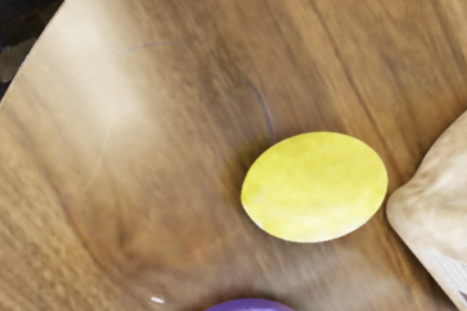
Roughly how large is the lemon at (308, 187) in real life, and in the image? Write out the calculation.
Physical size ≈ 5.6 cm
Endpoints: (243, 187), (387, 187)
Size in the image = 387 - 243 = 144 px
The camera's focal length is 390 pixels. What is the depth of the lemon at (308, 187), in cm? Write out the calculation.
Distance = focal length * physical size / size in the image = 390 * 5.6 / 144 = 15.2 cm
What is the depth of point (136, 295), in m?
0.182
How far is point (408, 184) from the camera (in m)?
0.190
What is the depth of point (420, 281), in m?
0.206
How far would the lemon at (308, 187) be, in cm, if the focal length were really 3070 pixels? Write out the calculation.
Distance = focal length * physical size / size in the image = 3070 * 5.6 / 144 = 119.4 cm
